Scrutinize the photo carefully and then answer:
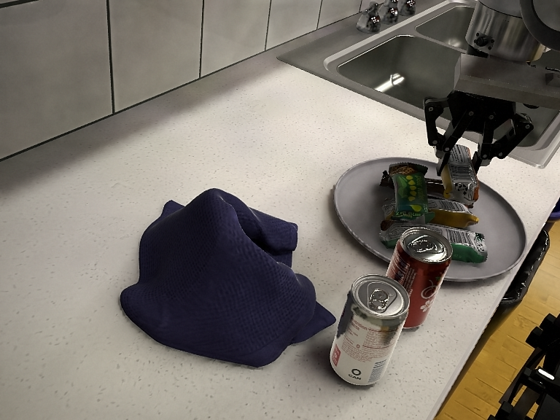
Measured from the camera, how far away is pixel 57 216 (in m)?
0.699

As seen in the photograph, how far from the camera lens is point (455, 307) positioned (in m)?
0.667

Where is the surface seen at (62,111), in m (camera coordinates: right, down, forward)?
(-0.312, -0.141, 0.816)

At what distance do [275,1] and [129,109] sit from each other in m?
0.401

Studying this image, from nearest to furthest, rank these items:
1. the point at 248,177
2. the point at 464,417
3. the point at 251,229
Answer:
the point at 251,229
the point at 248,177
the point at 464,417

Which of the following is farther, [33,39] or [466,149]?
[466,149]

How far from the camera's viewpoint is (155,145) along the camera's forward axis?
0.853 metres

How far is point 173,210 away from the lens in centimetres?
73.1

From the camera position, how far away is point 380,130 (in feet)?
3.221

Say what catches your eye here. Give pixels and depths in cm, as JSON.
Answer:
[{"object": "orange snack bar", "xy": [460, 187], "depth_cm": 71.7}, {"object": "dark blue towel", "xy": [227, 254], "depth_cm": 52.9}, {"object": "silver soda can", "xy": [359, 364], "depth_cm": 53.4}, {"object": "green yellow snack bar", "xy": [413, 192], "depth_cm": 76.1}]

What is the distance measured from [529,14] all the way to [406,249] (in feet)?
0.800

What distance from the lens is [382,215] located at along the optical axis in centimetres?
78.3

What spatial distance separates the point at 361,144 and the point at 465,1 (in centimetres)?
97.9

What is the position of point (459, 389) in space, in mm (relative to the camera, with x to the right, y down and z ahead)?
(513, 515, 1633)

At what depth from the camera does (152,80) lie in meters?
0.941

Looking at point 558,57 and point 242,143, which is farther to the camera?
point 558,57

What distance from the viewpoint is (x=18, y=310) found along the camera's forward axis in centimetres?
57.9

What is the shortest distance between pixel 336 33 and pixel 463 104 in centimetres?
68.1
